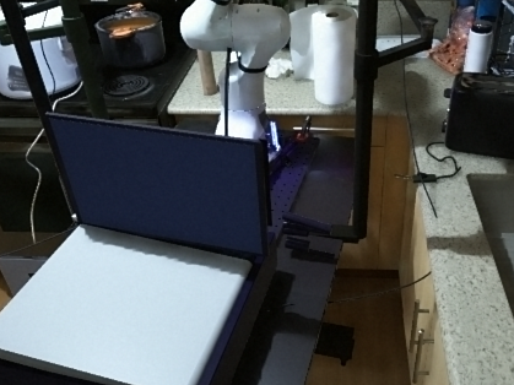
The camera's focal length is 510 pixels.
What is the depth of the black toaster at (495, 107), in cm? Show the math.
True size ≈ 22.3 cm
Edge pixels: (490, 156), (499, 74)
Size in pixels = √((499 - 490)² + (156 - 74)²) = 82 px
Distance from the camera = focal length · true size / size in pixels = 510 · 22.3 / 82 = 138.7 cm
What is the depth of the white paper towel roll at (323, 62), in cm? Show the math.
True size ≈ 32.1 cm
Edge pixels: (323, 4), (323, 102)
Size in pixels = 102 - 4 = 98 px
Distance from the camera = focal length · true size / size in pixels = 510 · 32.1 / 98 = 167.1 cm
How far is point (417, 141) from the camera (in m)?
1.460
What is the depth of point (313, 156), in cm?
141.3
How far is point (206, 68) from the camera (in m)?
1.670
